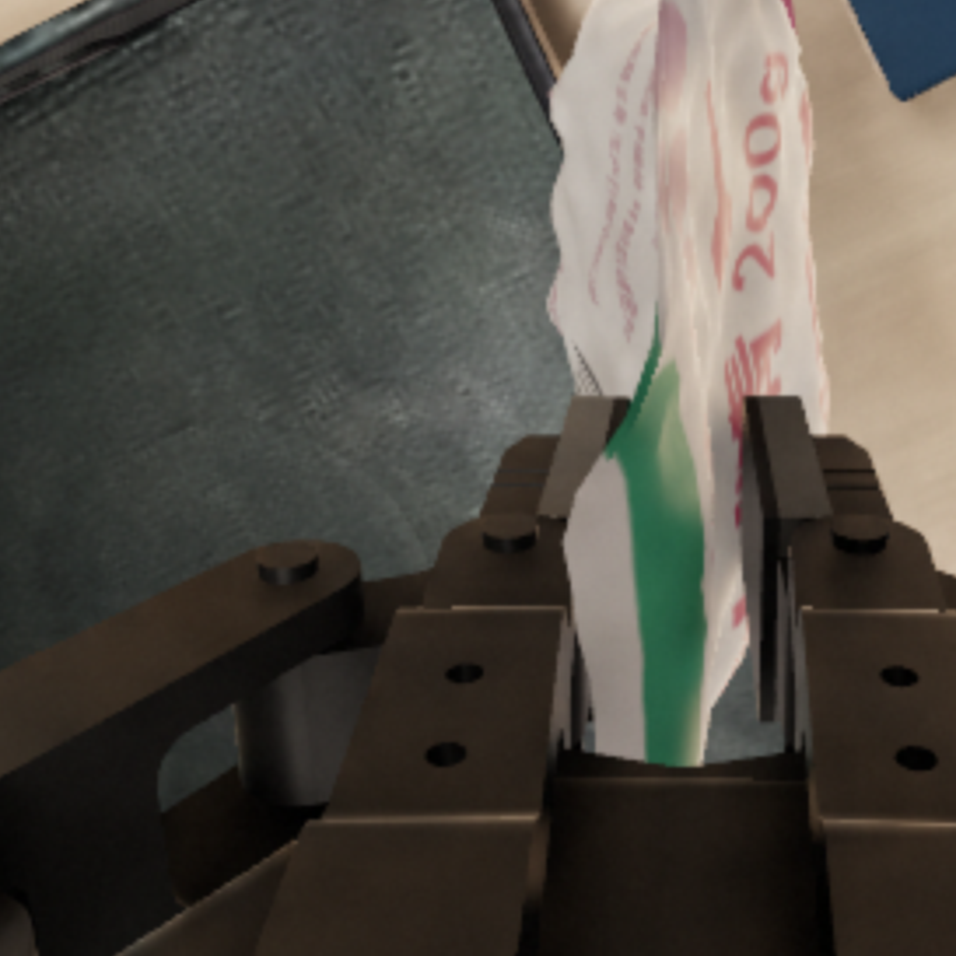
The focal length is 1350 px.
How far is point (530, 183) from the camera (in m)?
0.305
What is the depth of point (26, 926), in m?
0.084
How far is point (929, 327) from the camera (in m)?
0.318
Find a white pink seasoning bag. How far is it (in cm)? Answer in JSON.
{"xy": [656, 579], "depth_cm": 10.4}
